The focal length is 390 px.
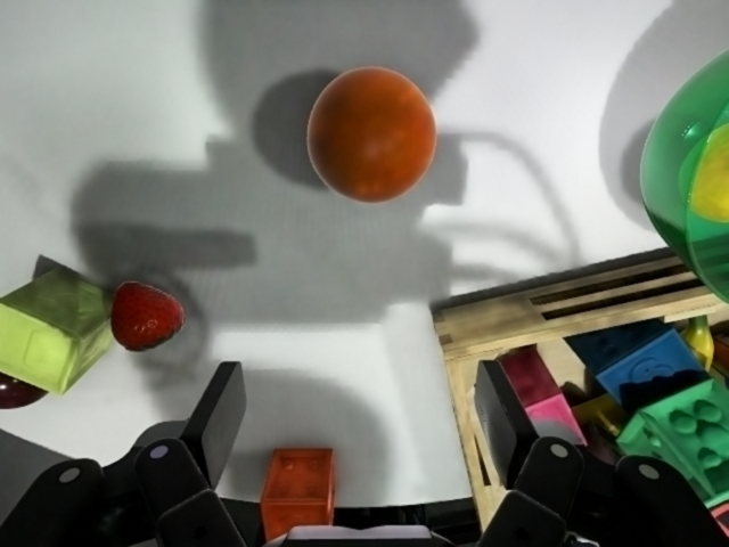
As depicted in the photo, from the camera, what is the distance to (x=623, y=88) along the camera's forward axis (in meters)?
0.24

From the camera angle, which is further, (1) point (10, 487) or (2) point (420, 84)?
(1) point (10, 487)

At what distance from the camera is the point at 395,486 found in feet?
1.23

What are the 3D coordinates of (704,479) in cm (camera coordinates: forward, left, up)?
(21.3, -18.4, -11.1)

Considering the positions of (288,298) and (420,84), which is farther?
(288,298)

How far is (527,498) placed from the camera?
0.08 meters

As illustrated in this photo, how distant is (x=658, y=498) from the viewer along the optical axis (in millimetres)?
85

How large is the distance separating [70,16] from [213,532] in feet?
0.94

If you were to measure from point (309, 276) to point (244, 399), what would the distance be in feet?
0.50

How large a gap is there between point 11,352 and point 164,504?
0.26m

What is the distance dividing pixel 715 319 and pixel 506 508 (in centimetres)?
32.1

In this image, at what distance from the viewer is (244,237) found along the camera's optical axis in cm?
27.8

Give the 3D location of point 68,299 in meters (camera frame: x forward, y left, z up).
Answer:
(0.271, 0.204, -0.018)

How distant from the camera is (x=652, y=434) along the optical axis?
0.24m

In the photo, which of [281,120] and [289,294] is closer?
[281,120]

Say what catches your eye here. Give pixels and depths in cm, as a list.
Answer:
- small red toy [147, 309]: 26.2 cm
- orange ball [379, 152]: 18.6 cm

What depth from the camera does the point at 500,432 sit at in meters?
0.12

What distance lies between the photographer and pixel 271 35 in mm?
230
